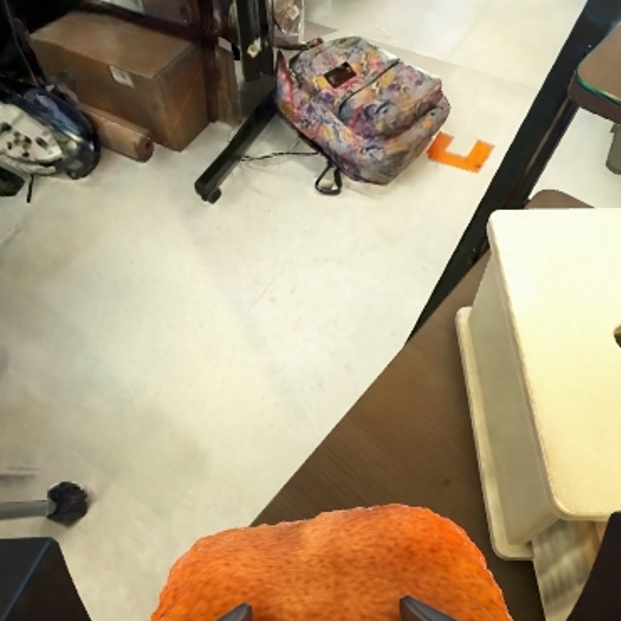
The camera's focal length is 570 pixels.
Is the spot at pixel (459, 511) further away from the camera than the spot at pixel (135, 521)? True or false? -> False
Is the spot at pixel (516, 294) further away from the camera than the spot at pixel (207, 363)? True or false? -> False
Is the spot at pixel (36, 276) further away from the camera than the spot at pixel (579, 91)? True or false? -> True
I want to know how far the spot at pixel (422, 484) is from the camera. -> Looks like 34.0 cm.
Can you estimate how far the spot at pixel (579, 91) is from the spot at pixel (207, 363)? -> They're about 96.2 cm apart.
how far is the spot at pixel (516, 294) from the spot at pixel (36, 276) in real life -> It comes to 128.2 cm.
